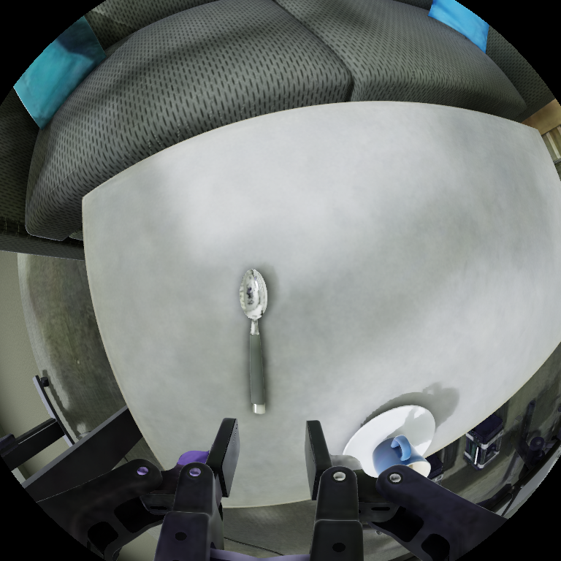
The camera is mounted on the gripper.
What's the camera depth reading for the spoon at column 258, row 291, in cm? 23.7 cm
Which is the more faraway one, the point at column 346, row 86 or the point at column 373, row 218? The point at column 346, row 86
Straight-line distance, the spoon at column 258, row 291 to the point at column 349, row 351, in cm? 12.2 cm
